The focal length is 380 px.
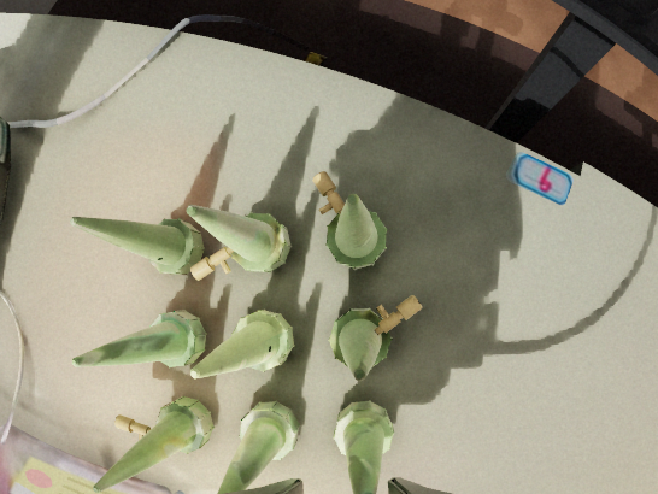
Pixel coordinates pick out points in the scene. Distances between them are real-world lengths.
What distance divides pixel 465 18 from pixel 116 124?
1.155 m

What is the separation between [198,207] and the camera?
11.9 cm

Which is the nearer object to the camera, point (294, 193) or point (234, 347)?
point (234, 347)

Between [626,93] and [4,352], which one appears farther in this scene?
[626,93]

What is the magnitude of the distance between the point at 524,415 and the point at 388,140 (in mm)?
182

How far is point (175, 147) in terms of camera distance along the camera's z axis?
0.739 ft

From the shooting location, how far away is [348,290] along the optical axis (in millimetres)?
206

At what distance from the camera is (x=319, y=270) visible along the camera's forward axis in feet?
0.685

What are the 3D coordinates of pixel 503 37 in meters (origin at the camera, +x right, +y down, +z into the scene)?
(0.534, -0.663, 0.988)

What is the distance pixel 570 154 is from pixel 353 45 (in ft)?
2.342

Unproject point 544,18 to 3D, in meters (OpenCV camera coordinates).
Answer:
(0.711, -0.783, 0.987)

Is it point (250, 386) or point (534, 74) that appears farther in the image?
point (534, 74)

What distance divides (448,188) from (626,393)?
0.182m

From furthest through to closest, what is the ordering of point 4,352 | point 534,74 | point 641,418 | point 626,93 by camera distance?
1. point 626,93
2. point 534,74
3. point 4,352
4. point 641,418

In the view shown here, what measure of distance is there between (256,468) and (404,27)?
1.188m

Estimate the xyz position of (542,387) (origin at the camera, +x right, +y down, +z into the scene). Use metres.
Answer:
(0.125, 0.083, 0.190)

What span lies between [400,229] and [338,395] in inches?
3.88

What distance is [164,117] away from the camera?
0.751 ft

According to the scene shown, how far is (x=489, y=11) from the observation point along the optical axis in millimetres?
1003

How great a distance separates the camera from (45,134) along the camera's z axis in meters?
0.239

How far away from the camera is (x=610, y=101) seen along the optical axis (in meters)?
0.937

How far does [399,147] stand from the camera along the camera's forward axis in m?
0.213

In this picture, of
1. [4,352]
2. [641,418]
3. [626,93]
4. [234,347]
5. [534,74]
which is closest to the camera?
[234,347]
